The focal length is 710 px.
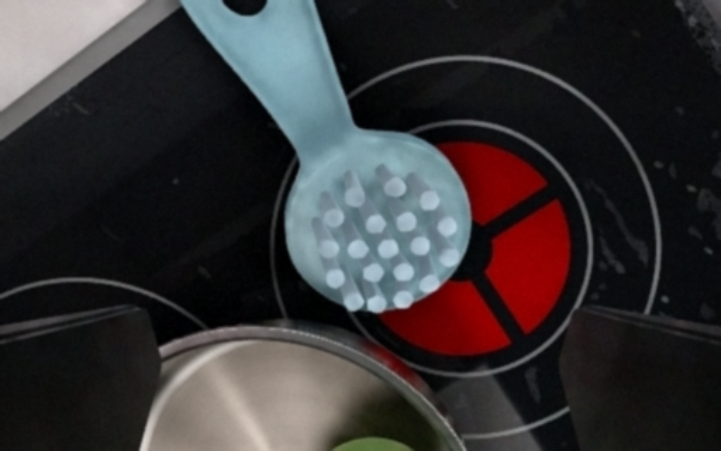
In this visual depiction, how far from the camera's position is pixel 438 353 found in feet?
0.56

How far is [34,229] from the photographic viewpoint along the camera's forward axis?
183 millimetres

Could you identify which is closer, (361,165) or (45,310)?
(361,165)

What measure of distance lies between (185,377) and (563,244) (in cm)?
9.8

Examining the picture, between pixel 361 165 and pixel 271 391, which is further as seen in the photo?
pixel 271 391

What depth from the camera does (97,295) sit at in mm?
182

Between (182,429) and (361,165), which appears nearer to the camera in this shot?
(361,165)

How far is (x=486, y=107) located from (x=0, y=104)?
0.410ft

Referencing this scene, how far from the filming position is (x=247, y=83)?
16.6cm

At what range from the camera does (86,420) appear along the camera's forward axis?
0.236ft

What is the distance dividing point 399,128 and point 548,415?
0.251ft

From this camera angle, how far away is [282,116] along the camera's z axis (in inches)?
6.36

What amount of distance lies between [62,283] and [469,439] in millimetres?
110

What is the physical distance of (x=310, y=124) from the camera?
0.16 m

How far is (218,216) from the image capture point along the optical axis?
176mm

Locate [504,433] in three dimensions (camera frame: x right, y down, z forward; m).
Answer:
(0.035, 0.050, 0.171)

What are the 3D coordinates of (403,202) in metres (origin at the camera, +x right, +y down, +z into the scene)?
(0.009, -0.005, 0.154)

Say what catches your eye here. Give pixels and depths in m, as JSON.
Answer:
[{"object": "light blue utensil", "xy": [359, 195], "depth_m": 0.142}]
